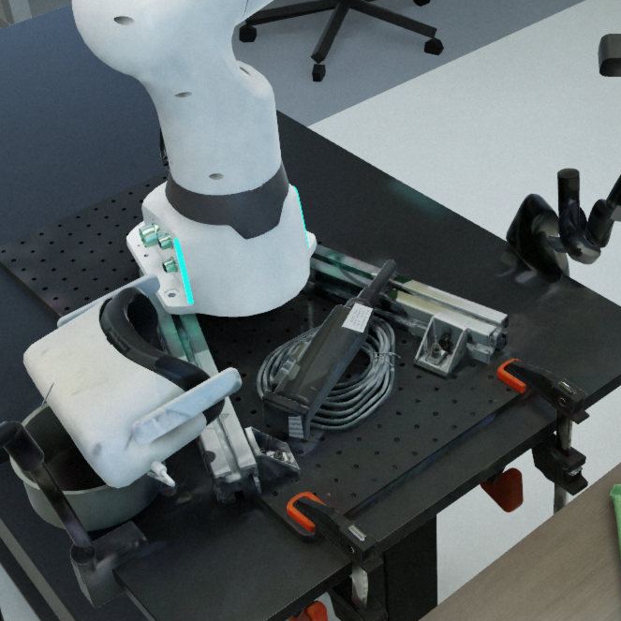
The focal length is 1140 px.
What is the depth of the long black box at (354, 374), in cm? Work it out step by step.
Actual size ≈ 9.8 cm
Endpoints: (317, 327), (379, 405)
Size in the image = √((379 - 317)² + (405 - 327)²) = 100 px
Depth = focal length × actual size / size in the image = 1140 × 9.8 / 100 = 111.7 cm
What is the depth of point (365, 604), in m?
1.005
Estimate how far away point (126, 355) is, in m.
0.970
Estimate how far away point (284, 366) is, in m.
1.092
